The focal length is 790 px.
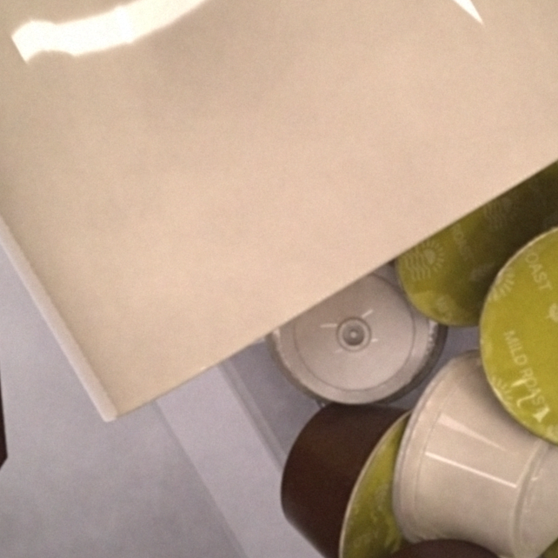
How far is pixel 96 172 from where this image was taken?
0.12 m

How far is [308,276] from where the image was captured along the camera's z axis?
4.72 inches

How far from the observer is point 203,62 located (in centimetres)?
11.9

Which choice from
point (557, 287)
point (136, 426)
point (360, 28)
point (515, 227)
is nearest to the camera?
point (360, 28)

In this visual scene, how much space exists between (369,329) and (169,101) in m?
0.09

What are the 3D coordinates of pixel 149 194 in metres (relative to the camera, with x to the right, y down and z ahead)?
(-0.020, -0.013, 0.121)

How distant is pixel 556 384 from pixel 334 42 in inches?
3.78

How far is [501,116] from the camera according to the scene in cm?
11.4

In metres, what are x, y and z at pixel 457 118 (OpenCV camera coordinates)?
(0.026, -0.023, 0.115)

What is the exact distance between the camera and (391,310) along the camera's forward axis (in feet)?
0.64

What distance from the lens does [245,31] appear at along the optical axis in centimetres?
11.8

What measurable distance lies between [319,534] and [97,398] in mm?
76

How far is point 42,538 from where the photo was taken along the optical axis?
352 millimetres

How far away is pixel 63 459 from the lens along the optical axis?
348 mm

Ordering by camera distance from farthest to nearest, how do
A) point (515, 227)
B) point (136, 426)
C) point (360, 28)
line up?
1. point (136, 426)
2. point (515, 227)
3. point (360, 28)

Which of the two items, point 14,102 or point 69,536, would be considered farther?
point 69,536

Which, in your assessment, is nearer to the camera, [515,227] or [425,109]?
[425,109]

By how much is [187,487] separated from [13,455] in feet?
0.26

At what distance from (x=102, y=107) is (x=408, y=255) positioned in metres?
0.09

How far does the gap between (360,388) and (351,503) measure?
31mm

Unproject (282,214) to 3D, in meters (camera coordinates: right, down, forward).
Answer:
(0.001, -0.010, 0.120)

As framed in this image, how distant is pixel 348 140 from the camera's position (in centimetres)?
11.8

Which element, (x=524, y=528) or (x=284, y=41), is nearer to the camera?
(x=284, y=41)
